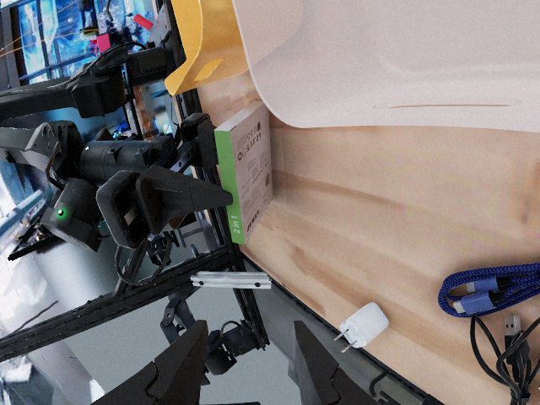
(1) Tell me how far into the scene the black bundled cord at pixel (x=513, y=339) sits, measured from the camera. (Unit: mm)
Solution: 95
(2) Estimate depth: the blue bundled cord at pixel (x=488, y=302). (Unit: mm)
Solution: 114
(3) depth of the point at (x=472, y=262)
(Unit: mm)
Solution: 131
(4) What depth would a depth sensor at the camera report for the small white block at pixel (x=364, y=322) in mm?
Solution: 210
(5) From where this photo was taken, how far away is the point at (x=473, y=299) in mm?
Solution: 122
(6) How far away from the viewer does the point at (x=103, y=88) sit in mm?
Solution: 324
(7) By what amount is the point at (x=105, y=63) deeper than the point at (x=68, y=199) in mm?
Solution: 74
